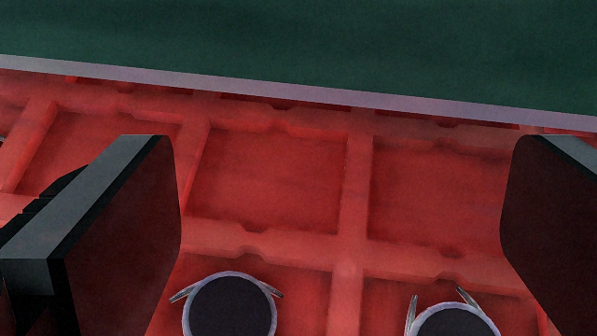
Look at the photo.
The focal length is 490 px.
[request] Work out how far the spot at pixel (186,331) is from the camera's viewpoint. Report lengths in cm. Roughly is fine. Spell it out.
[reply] twenty-three centimetres
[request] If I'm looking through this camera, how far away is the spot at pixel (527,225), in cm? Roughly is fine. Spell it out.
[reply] seven centimetres
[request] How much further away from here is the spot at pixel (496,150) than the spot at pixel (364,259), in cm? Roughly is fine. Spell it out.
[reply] four centimetres
